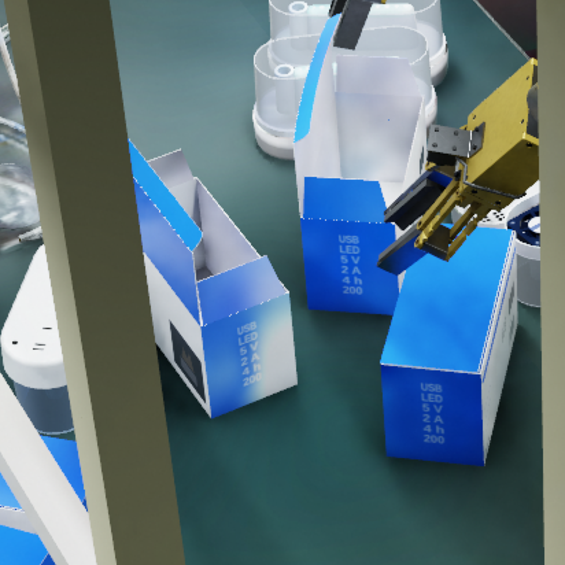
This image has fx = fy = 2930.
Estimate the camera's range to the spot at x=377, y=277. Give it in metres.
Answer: 2.65
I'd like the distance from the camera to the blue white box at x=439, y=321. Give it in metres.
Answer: 2.51
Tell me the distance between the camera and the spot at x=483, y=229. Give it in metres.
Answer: 2.59
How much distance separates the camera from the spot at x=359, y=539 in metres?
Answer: 2.47
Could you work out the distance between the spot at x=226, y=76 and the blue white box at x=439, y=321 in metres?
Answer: 0.56
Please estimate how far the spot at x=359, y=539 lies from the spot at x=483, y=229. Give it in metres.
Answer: 0.31
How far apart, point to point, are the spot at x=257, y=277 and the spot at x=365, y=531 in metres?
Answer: 0.24
